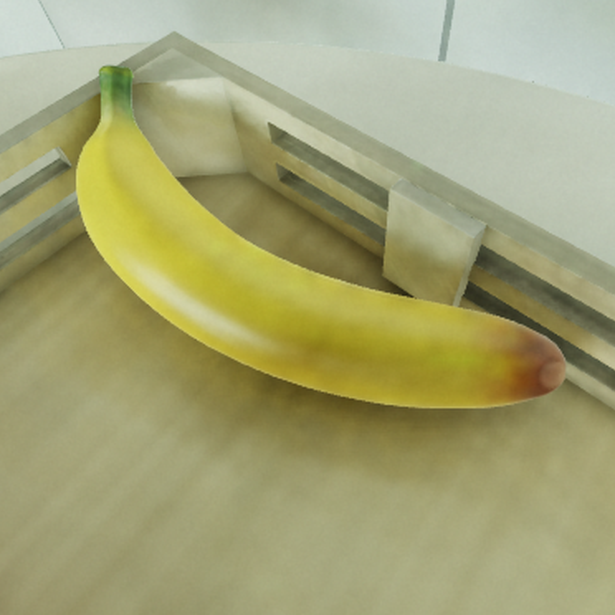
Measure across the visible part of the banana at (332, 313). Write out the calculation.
True size ≈ 15.1 cm
Edges: (82, 152), (479, 408)
Size in the image = √((479 − 82)² + (408 − 152)²) = 472 px
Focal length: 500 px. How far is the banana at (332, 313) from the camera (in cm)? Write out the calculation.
Depth = focal length × true size / size in the image = 500 × 15.1 / 472 = 16.0 cm
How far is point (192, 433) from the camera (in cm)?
16.6
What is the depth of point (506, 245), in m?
0.14
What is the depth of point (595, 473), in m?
0.15
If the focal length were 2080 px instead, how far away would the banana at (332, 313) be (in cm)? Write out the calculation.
Depth = focal length × true size / size in the image = 2080 × 15.1 / 472 = 66.5 cm
